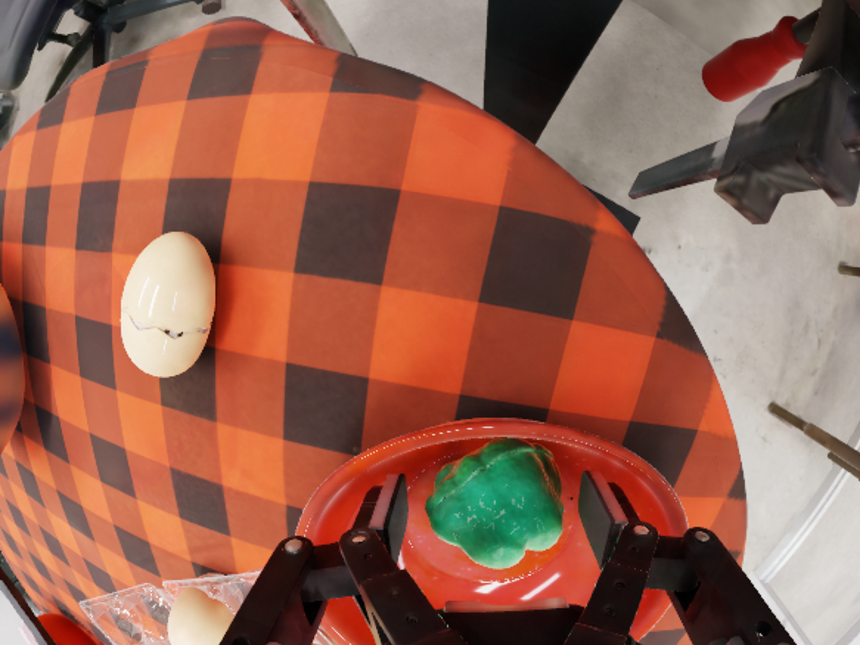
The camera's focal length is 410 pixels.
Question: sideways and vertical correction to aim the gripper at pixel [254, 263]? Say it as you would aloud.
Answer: one hundred six millimetres left, then ninety-two millimetres up

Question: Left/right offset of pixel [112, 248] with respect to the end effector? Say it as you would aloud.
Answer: two hundred six millimetres left

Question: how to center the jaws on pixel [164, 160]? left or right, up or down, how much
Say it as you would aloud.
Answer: one hundred sixty-three millimetres left, then one hundred fifty millimetres up

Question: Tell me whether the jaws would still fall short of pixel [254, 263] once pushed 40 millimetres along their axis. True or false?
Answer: false

